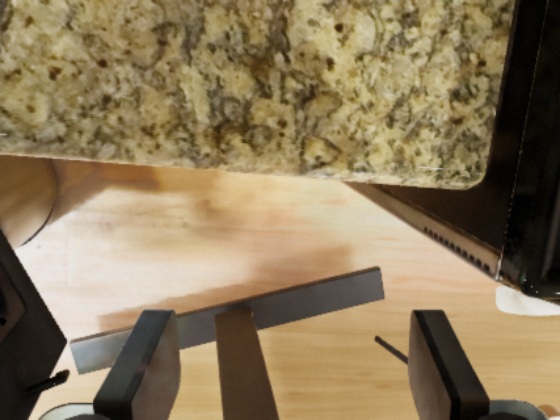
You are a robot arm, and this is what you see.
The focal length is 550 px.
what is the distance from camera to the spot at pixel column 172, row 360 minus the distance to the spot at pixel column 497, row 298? Approx. -0.565 metres
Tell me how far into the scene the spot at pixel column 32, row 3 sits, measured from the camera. Approx. 0.366 metres
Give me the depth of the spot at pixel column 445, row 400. Approx. 0.102 metres
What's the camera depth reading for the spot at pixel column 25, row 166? Approx. 1.031 metres
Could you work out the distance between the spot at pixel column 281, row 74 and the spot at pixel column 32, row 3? Approx. 0.171 metres
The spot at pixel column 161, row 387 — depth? Approx. 0.120 metres
